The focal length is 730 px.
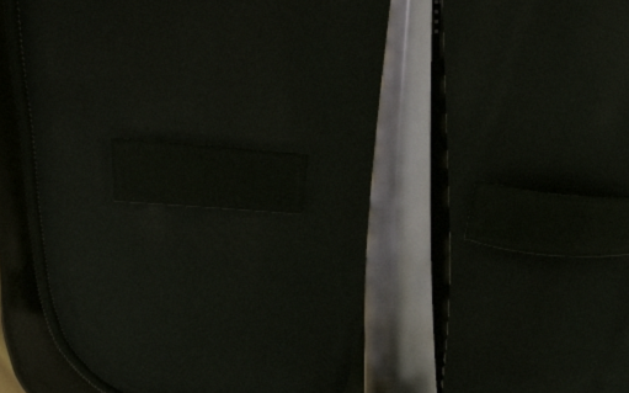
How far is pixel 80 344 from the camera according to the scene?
0.625ft

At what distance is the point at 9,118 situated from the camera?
0.154m

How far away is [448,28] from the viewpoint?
14.9cm

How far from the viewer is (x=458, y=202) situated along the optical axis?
17.1 centimetres

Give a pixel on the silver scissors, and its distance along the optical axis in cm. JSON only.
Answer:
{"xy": [405, 376], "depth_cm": 9.8}

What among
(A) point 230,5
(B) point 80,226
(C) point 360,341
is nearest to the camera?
(A) point 230,5

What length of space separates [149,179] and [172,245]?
2.0cm

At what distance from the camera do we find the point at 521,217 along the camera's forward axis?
6.56 inches

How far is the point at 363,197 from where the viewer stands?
171 mm

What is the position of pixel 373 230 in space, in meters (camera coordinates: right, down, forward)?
(0.007, 0.004, 0.086)

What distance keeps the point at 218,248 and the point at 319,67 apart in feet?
0.173

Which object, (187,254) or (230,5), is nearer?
(230,5)

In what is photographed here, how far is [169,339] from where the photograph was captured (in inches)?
7.58

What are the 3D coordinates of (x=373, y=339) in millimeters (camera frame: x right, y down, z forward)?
(8, 19, 95)

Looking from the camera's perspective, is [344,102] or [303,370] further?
[303,370]

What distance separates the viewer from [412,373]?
0.321 feet

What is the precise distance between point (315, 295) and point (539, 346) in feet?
0.206

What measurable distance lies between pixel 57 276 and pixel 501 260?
109 millimetres
